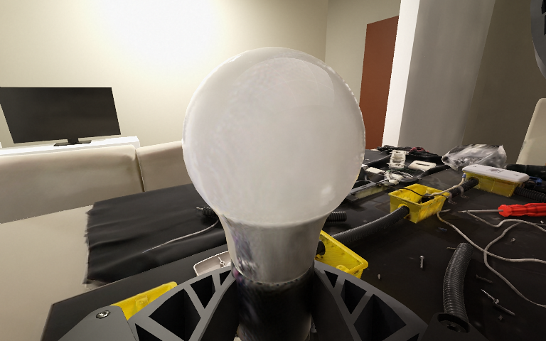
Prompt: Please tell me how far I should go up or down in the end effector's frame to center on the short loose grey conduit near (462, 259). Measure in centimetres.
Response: Down: 9.5 cm.

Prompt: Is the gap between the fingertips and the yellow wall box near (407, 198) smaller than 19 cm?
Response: No.

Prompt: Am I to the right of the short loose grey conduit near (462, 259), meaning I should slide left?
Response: No.

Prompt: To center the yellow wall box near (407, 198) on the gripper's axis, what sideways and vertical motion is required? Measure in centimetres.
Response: Right: 25.8 cm, then down: 3.9 cm.

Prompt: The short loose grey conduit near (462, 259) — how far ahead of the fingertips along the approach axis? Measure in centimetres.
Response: 21.7 cm.

